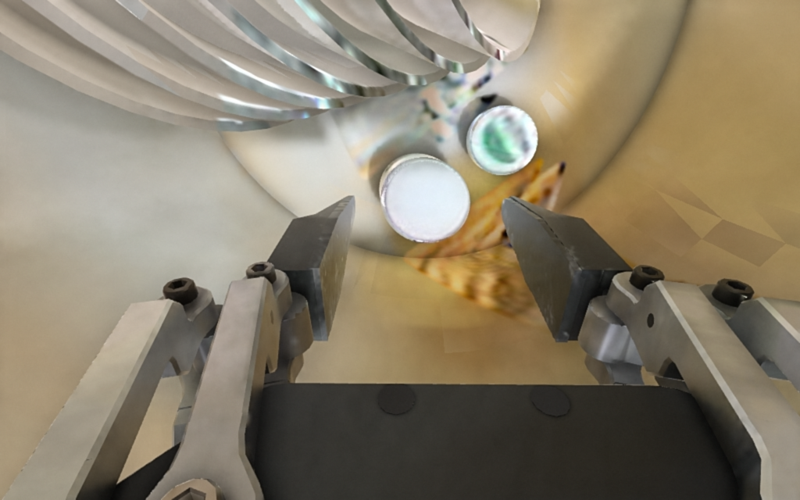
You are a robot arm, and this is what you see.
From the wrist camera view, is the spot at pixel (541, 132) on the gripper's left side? No.
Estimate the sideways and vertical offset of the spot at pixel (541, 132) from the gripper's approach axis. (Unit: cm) Right by 5.7 centimeters and up by 1.4 centimeters.
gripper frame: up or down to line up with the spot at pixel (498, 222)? Down.
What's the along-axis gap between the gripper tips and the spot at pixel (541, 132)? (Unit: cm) 5.7 centimeters.
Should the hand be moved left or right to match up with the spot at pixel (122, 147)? Left.
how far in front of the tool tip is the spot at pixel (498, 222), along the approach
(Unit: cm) 4.8 centimeters.
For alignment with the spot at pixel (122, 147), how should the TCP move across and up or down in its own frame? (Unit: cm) Left by 11.3 centimeters and up by 1.8 centimeters.
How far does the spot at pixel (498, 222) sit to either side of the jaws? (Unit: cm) Right by 4.0 centimeters.
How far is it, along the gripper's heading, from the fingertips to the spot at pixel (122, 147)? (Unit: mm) 10 millimeters.
